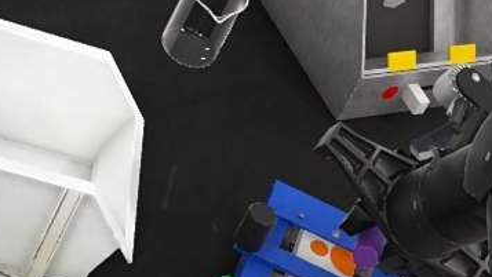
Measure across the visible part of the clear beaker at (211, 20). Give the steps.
True size ≈ 4.9 cm
Edge pixels: (177, 4), (230, 30)
Size in pixels = √((230 - 177)² + (30 - 4)²) = 59 px
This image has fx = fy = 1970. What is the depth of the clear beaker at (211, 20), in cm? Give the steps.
Depth = focal length · true size / size in pixels = 1970 · 4.9 / 59 = 163.6 cm
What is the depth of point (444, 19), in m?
1.808
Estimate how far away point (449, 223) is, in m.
1.197
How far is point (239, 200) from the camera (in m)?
1.597
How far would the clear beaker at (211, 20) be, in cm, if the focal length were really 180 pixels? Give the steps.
Depth = focal length · true size / size in pixels = 180 · 4.9 / 59 = 14.9 cm
